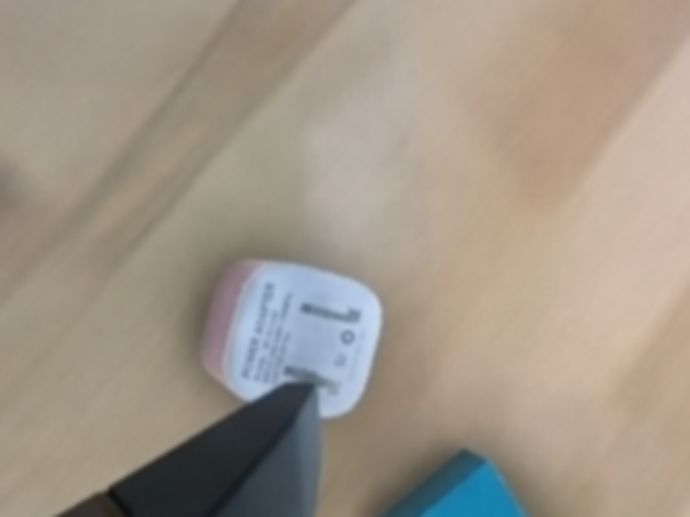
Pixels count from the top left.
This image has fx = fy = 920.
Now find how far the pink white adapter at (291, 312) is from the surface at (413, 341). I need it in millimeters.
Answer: About 54 mm apart.
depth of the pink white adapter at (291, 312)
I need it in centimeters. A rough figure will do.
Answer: About 18 cm from the camera.
